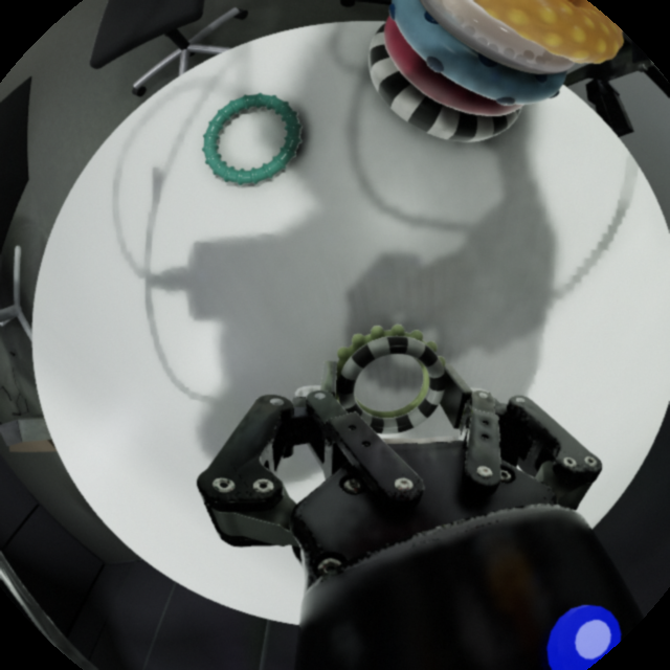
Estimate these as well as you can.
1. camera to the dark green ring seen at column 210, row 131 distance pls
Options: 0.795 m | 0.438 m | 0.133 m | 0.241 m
0.133 m
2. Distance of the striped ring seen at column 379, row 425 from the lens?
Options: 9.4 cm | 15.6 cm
15.6 cm
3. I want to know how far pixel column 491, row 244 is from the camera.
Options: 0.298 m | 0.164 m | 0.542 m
0.164 m
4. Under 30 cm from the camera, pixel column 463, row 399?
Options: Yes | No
Yes
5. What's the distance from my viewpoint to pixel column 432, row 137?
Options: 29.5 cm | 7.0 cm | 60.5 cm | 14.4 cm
14.4 cm
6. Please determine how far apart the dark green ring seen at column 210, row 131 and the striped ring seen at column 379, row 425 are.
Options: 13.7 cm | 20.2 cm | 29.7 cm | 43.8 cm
20.2 cm
